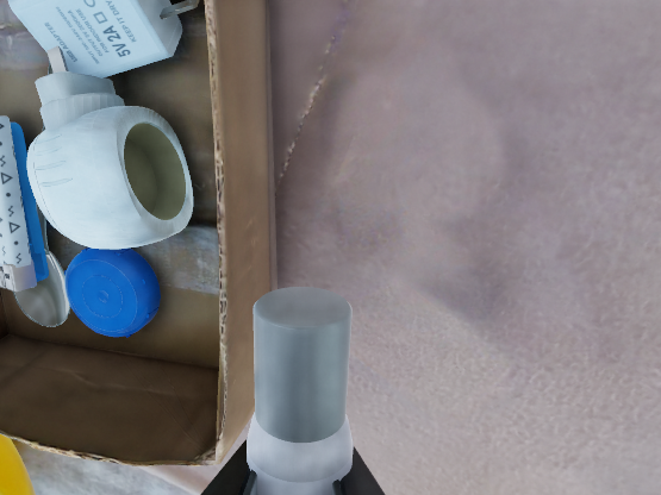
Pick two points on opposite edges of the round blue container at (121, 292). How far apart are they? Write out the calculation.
Actual size ≈ 4.9 cm
Endpoints: (65, 292), (160, 292)
Apparent size = 160 - 65 = 95 px
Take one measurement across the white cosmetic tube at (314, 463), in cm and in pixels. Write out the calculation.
Actual size ≈ 1.8 cm
Endpoints: (247, 463), (352, 463)
Apparent size = 352 - 247 = 105 px
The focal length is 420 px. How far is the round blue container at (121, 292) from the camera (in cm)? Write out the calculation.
Distance from the camera = focal length * actual size / apparent size = 420 * 4.9 / 95 = 21.7 cm
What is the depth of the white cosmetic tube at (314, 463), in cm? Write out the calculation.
Distance from the camera = focal length * actual size / apparent size = 420 * 1.8 / 105 = 7.2 cm
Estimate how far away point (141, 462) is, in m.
0.172
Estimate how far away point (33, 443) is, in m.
0.181
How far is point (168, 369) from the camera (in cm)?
22.7
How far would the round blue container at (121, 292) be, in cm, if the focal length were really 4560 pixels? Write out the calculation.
Distance from the camera = focal length * actual size / apparent size = 4560 * 4.9 / 95 = 235.2 cm
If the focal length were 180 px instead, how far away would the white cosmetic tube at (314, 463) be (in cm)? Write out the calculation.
Distance from the camera = focal length * actual size / apparent size = 180 * 1.8 / 105 = 3.1 cm
